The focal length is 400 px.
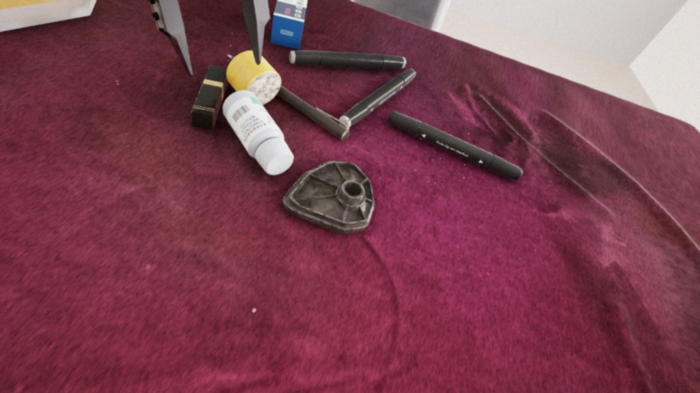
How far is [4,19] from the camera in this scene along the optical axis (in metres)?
0.36

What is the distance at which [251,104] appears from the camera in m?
0.34

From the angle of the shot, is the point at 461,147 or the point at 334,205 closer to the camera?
the point at 334,205

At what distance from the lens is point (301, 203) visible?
0.32 metres

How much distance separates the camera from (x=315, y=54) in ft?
1.46

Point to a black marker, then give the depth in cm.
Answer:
(437,140), 41.4 cm

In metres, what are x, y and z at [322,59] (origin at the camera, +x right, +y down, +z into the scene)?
(-0.031, -0.153, 0.451)

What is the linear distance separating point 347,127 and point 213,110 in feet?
0.41

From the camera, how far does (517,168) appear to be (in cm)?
41.0

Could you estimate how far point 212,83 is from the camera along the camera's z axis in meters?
0.37

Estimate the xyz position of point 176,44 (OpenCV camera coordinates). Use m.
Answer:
(-0.123, -0.108, 0.286)

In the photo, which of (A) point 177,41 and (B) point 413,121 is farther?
(B) point 413,121

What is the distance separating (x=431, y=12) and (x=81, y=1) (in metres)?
0.49

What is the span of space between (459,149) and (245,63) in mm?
223

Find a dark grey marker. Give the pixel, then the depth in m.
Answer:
[335, 56], 0.455 m

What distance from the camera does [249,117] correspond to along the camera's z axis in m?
0.33

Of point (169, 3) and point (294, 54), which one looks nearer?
point (169, 3)

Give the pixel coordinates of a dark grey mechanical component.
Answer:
(333, 198)

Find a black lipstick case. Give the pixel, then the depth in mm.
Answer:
(220, 78), 375 mm

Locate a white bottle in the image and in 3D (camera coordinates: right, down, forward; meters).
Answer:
(255, 128), at (-0.077, -0.055, 0.327)

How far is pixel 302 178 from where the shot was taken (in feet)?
1.09

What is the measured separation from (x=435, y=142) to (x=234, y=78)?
0.21 m
